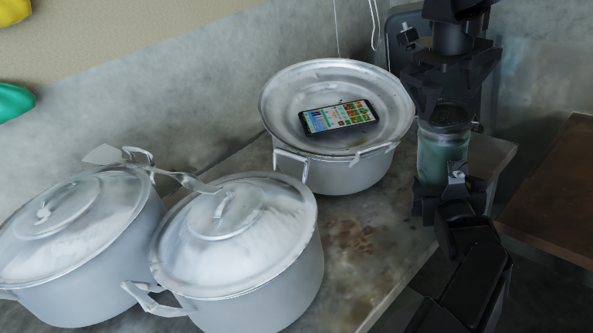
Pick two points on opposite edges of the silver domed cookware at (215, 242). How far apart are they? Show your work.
Actual size ≈ 26.5 cm
Endpoints: (152, 274), (313, 194)
Size in pixels = √((313 - 152)² + (274 - 194)²) = 180 px
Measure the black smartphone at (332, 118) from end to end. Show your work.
Actual size ≈ 17.0 cm
Endpoints: (301, 125), (375, 110)
Size in pixels = √((375 - 301)² + (125 - 110)²) = 76 px
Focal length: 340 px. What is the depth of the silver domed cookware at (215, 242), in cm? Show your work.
Depth = focal length × actual size / size in pixels = 340 × 26.5 / 180 = 50.1 cm
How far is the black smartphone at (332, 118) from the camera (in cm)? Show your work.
Depth = focal length × actual size / size in pixels = 340 × 17.0 / 76 = 76.1 cm
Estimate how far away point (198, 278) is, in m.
0.458
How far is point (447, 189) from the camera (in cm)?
56.3
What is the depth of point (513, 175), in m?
1.386
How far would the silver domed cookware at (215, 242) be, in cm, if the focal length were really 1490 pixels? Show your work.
Depth = focal length × actual size / size in pixels = 1490 × 26.5 / 180 = 219.4 cm
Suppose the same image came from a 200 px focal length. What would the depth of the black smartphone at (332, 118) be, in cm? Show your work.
Depth = focal length × actual size / size in pixels = 200 × 17.0 / 76 = 44.7 cm
